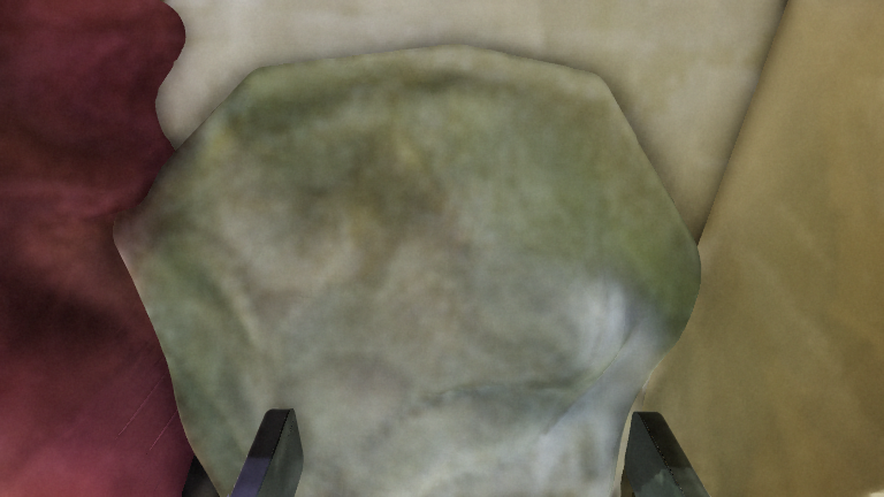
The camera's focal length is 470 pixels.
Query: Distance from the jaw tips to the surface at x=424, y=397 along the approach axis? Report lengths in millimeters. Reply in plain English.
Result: Still 12 mm.
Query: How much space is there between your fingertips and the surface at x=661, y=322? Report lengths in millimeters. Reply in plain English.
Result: I estimate 67 mm.
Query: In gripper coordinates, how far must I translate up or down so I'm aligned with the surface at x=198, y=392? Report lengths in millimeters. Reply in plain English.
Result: The gripper should go 37 mm down.
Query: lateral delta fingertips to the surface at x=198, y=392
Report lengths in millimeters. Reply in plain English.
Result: 108 mm left, more or less.
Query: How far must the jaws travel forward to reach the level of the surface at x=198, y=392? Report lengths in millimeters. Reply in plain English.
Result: 47 mm more.
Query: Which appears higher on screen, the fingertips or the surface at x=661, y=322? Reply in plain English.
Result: In the image, the surface at x=661, y=322 appears higher than the fingertips.
